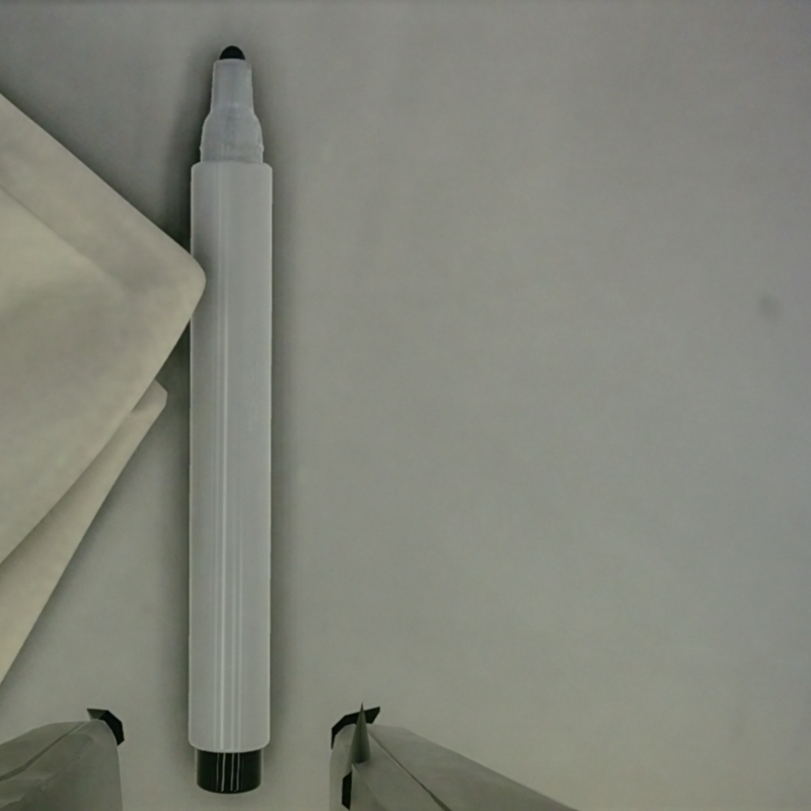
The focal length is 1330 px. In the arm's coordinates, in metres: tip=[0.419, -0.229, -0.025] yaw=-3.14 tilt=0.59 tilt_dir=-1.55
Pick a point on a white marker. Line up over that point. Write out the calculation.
White marker: pixel (235, 607)
Where the gripper would land: (243, 591)
Offset right in the picture ≈ -0.001 m
Offset up in the picture ≈ -0.002 m
Picture right, in the arm's axes = (cos(yaw), sin(yaw)) = (cos(-3.14), sin(-3.14)) = (-1.000, -0.002)
Picture up, in the arm's axes = (-sin(yaw), cos(yaw)) = (0.002, -1.000)
Move = offset right × picture right + offset up × picture up = -0.001 × (-1.000, -0.002) + (-0.002) × (0.002, -1.000) = (0.001, 0.002) m
New position = tip + move = (0.419, -0.229) + (0.001, 0.002) = (0.420, -0.227) m
Distance to move = √(0.001² + 0.002²) = 0.002 m
Lined up to begin with (within 0.02 m)? 0.002 < 0.02, so yes
